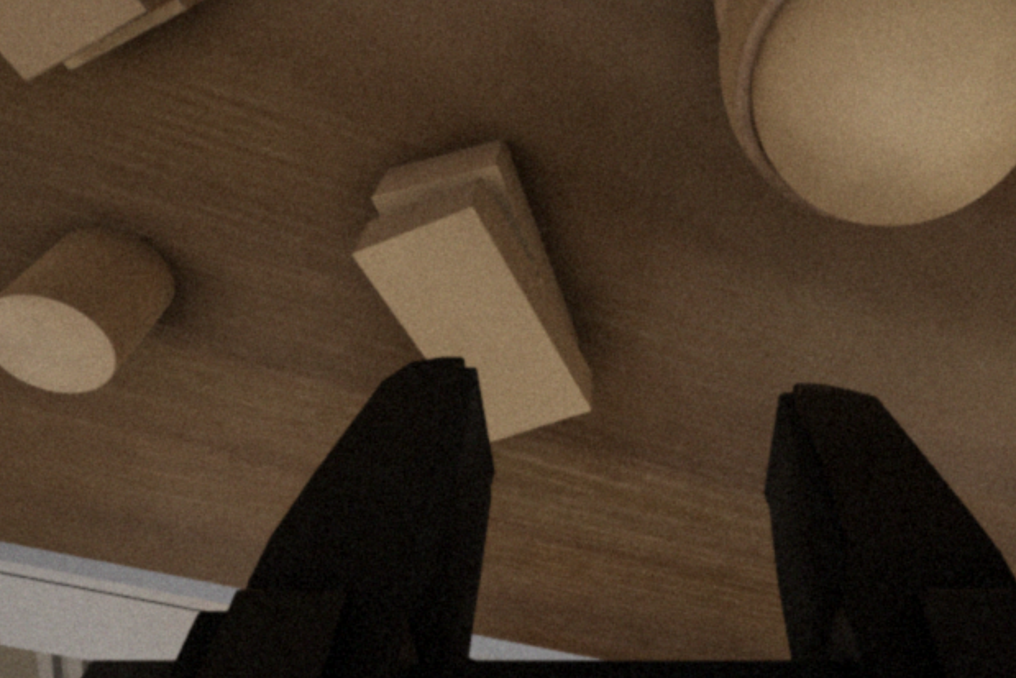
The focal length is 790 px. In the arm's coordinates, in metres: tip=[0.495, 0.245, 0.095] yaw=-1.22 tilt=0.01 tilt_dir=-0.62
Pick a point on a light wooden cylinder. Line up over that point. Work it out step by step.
Light wooden cylinder: at (91, 299)
Spot straight below the gripper: (621, 143)
Gap right in the image ≈ -0.119 m
Gap up in the image ≈ -0.026 m
Image right, in the arm's axes = (cos(yaw), sin(yaw)) = (cos(-1.22), sin(-1.22)) = (0.344, -0.939)
Image up, in the arm's axes = (-sin(yaw), cos(yaw)) = (0.939, 0.344)
Move = gap right · image right + gap up · image up = -0.119 · (0.344, -0.939) + (-0.026) · (0.939, 0.344) = (-0.065, 0.103) m
Target = tip + move = (0.495, 0.245) + (-0.065, 0.103) = (0.430, 0.348) m
Distance to move = √((-0.065)² + 0.103²) = 0.122 m
Lined up before the move (within 0.02 m)? 0.122 ≥ 0.02, so no
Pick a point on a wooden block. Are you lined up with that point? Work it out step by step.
Wooden block: at (417, 250)
Spot straight below the gripper: (621, 143)
Gap right in the image ≈ -0.043 m
Gap up in the image ≈ -0.011 m
Image right, in the arm's axes = (cos(yaw), sin(yaw)) = (cos(-1.22), sin(-1.22)) = (0.344, -0.939)
Image up, in the arm's axes = (-sin(yaw), cos(yaw)) = (0.939, 0.344)
Move = gap right · image right + gap up · image up = -0.043 · (0.344, -0.939) + (-0.011) · (0.939, 0.344) = (-0.025, 0.037) m
Target = tip + move = (0.495, 0.245) + (-0.025, 0.037) = (0.470, 0.282) m
Distance to move = √((-0.025)² + 0.037²) = 0.045 m
Lined up (within 0.02 m)? 0.045 ≥ 0.02, so no
